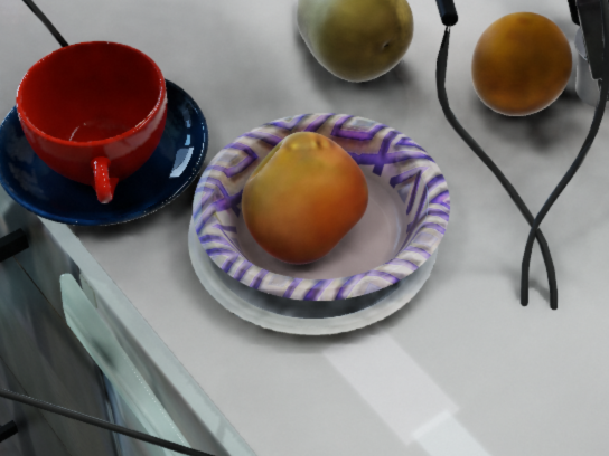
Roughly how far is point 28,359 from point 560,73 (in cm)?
60.7

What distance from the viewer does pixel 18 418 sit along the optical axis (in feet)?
4.83

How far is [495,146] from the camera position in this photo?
33.91 inches

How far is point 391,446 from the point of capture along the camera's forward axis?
2.359ft

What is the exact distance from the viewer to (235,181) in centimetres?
81.3

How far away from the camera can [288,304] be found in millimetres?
779

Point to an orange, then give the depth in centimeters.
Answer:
[512,67], 84.4 centimeters

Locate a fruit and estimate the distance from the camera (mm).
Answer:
[329,195], 763 mm

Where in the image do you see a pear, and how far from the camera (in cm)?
(366, 35), 85.1 cm

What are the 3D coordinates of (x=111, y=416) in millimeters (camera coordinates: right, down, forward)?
(-152, 148, 1035)

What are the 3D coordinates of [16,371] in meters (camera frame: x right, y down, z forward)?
(-0.290, 0.145, 1.324)

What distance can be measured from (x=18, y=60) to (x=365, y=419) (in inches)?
14.71

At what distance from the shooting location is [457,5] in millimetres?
951

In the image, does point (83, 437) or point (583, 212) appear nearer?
point (583, 212)

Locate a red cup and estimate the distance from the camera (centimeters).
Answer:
[76, 113], 85.2 centimeters

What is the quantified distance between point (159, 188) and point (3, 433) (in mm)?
759

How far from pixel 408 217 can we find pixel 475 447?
0.16 metres

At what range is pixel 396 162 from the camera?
817mm

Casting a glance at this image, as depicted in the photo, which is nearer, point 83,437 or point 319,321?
point 319,321

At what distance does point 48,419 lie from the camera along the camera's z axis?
1.30 metres

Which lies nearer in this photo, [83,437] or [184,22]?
[184,22]
